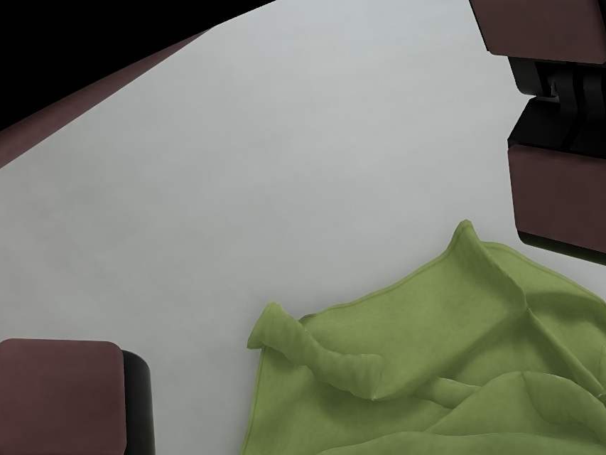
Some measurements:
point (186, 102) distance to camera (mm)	281
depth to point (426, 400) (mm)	211
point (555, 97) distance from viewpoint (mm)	165
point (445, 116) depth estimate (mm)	282
